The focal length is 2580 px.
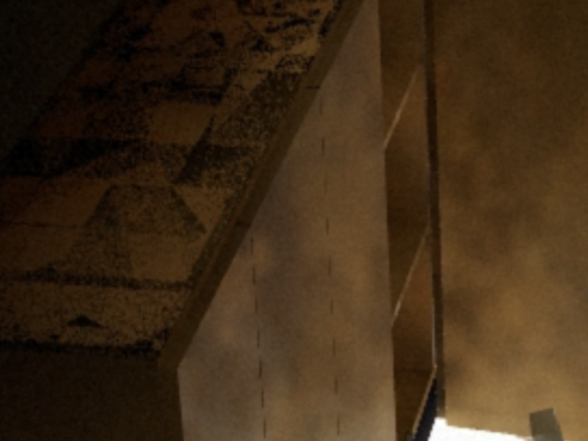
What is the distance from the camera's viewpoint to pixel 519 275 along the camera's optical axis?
13.587 feet

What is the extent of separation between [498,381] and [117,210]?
1415mm

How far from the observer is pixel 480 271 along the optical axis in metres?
4.161

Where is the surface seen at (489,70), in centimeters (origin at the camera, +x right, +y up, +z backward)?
(30.2, 23.2, -398.5)

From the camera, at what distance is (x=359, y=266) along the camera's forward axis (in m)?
3.534

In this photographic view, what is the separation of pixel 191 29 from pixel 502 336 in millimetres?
1024

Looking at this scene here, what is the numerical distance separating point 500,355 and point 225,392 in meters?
1.438

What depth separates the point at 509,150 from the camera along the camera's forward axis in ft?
13.254

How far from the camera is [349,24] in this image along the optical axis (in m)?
3.385

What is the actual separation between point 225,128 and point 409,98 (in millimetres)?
956

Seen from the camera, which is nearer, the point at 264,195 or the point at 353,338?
the point at 264,195

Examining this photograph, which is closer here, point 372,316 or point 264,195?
point 264,195

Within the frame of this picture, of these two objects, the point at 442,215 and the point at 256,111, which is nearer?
the point at 256,111

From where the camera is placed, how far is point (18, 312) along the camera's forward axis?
9.114 feet

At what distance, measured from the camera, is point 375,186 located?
3.603 meters

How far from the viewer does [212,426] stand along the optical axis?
280.2 cm

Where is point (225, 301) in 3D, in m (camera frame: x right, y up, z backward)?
(-0.075, -0.089, -2.824)
